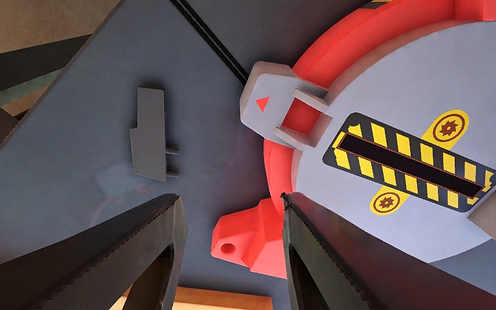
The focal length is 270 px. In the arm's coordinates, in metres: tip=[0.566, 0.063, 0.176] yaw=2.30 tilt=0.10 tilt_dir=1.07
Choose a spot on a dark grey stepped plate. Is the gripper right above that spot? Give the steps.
Dark grey stepped plate: at (144, 139)
Going straight down, the gripper lands at: (236, 96)
Gap right in the picture ≈ -0.059 m
Gap up in the picture ≈ -0.026 m
Picture right, in the arm's axes = (cos(yaw), sin(yaw)) = (cos(2.30), sin(2.30)) = (-0.666, 0.746)
Picture up, in the arm's axes = (-sin(yaw), cos(yaw)) = (-0.746, -0.666)
Move = gap right × picture right + gap up × picture up = -0.059 × (-0.666, 0.746) + (-0.026) × (-0.746, -0.666) = (0.059, -0.027) m
Target = tip + move = (0.566, 0.063) + (0.059, -0.027) = (0.625, 0.036) m
Distance to move = √(0.059² + (-0.027)²) = 0.065 m
Lined up (within 0.02 m)? 0.065 ≥ 0.02, so no
